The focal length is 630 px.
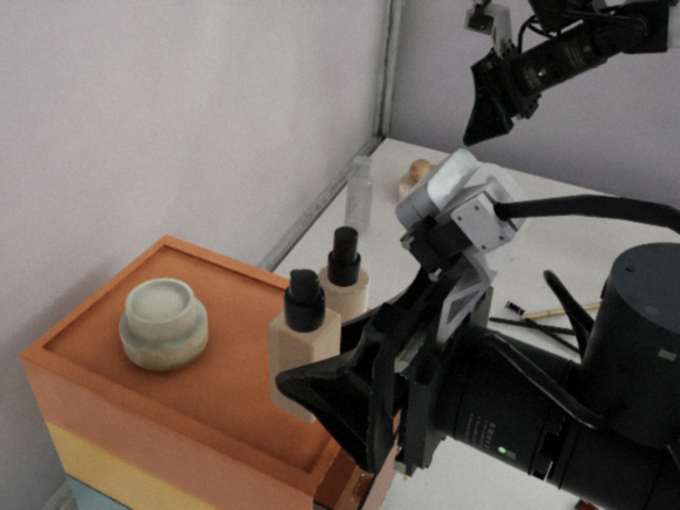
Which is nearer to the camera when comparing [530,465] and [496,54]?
[530,465]

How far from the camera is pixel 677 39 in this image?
0.694 m

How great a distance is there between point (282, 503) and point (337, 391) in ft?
0.322

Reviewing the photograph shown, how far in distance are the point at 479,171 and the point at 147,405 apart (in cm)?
27.0

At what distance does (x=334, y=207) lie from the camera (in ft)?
3.257

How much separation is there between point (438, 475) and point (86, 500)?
1.085ft

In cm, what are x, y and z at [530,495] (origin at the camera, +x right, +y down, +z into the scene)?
(18.8, 23.8, 61.7)

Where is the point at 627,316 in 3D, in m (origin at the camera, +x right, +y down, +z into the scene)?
(0.101, 0.021, 0.219)

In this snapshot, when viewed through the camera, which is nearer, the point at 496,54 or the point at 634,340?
the point at 634,340

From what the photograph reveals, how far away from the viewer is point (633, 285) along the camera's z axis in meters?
0.225

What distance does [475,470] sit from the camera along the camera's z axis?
637 millimetres

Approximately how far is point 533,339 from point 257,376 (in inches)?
18.18

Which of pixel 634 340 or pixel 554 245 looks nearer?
pixel 634 340

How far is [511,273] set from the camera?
0.886 m

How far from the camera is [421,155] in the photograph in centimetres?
113.8

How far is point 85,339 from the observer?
456 millimetres

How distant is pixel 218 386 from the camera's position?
42.9cm
